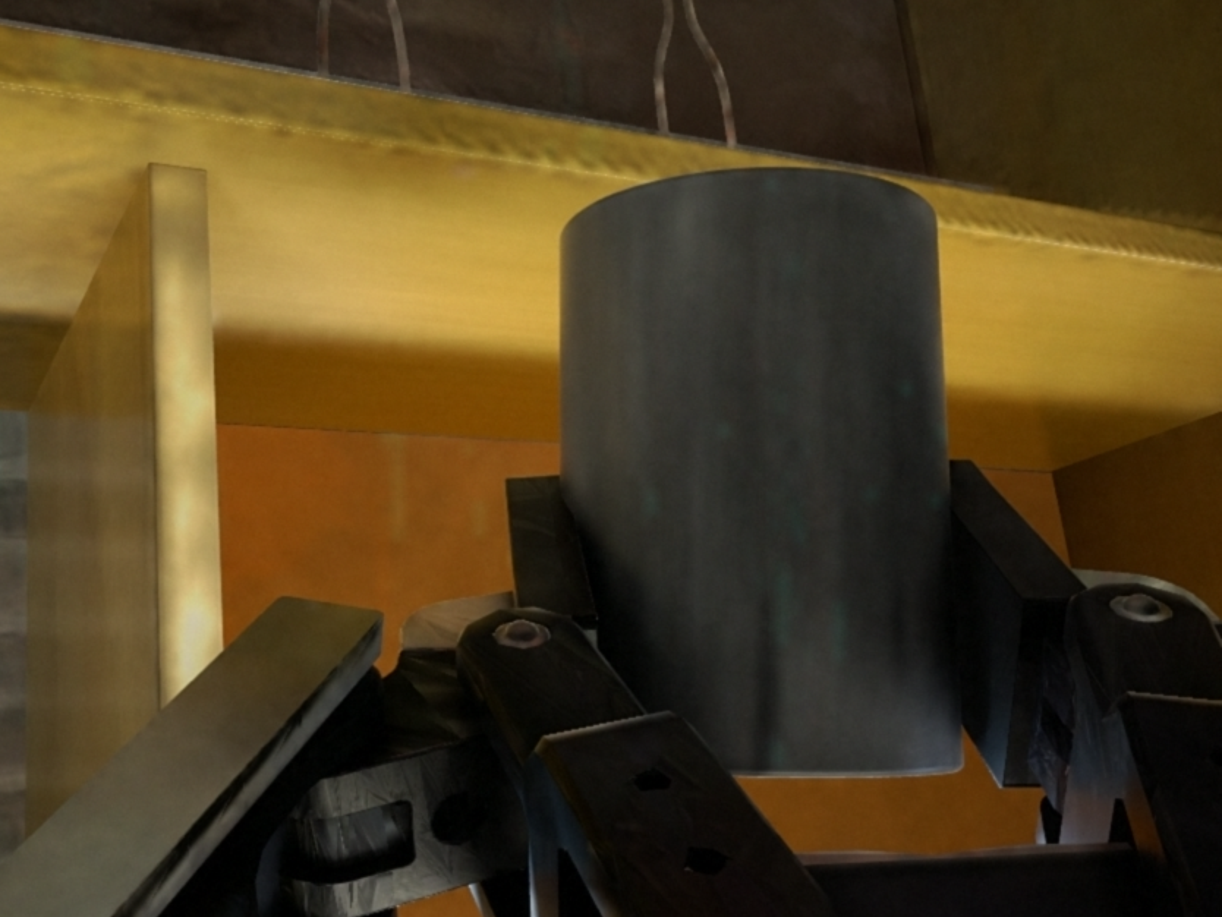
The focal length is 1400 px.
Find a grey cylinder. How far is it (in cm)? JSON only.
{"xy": [791, 425], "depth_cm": 14.0}
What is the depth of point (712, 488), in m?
0.140
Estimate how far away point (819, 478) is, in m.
0.139
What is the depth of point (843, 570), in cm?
13.8
